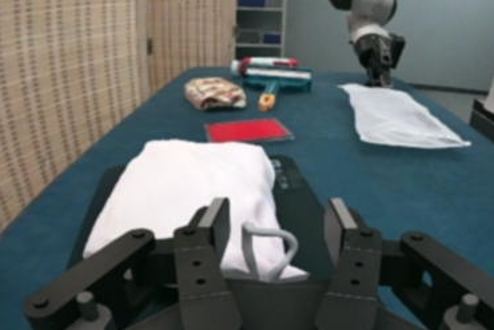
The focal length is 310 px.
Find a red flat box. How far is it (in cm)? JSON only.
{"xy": [232, 131], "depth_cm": 48.0}
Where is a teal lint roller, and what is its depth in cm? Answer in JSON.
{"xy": [303, 78], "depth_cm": 74.5}
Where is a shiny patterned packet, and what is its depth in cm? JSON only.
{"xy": [228, 95], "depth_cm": 60.2}
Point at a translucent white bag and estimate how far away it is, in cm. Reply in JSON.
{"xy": [394, 118], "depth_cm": 47.4}
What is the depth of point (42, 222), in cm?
24.7
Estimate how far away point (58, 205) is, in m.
0.278
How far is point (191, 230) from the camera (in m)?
0.106
